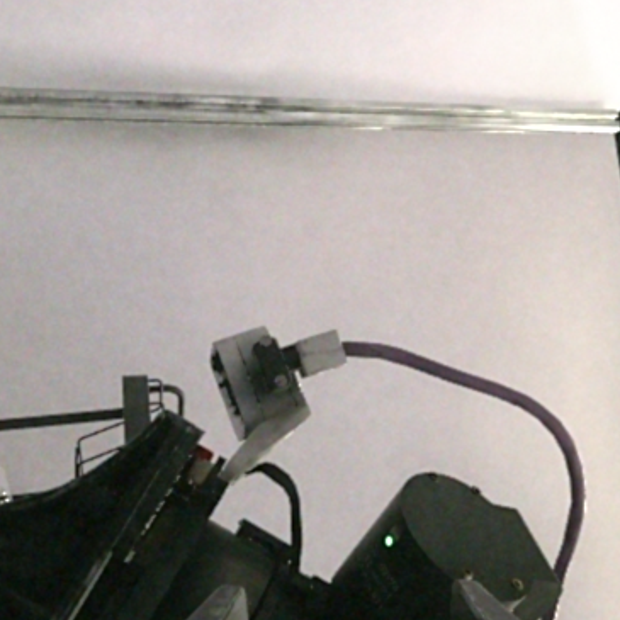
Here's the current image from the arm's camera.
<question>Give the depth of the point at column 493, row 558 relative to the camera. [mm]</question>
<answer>About 254 mm.</answer>
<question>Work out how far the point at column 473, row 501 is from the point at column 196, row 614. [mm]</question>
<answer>Close to 178 mm.</answer>
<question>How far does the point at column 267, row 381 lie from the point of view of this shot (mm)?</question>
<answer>It's 305 mm away.</answer>
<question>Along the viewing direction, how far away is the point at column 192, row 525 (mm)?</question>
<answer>Close to 273 mm.</answer>
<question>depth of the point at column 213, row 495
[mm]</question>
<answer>Around 271 mm.</answer>
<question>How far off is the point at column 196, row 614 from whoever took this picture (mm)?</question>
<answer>That's 120 mm.</answer>
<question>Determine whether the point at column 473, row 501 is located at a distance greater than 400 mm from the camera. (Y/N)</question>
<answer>N</answer>
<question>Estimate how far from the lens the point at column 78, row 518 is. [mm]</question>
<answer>That's 263 mm.</answer>
